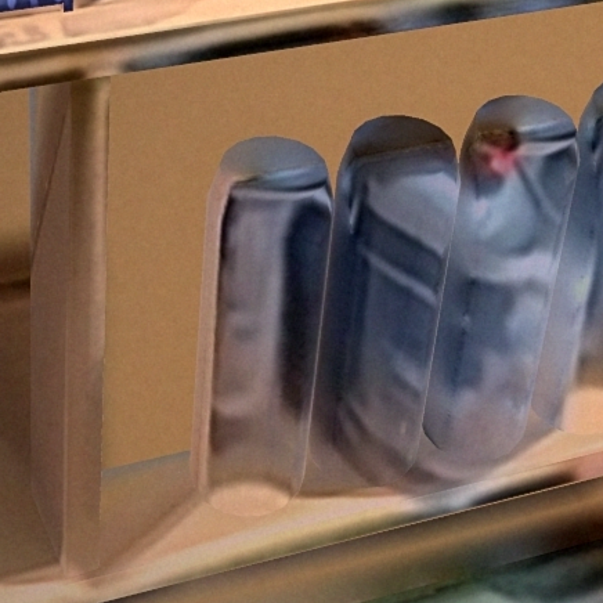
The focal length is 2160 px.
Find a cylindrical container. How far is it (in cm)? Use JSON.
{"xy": [235, 372], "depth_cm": 111.6}
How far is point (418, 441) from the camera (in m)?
1.23
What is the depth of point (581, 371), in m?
1.24
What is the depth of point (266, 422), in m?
1.14
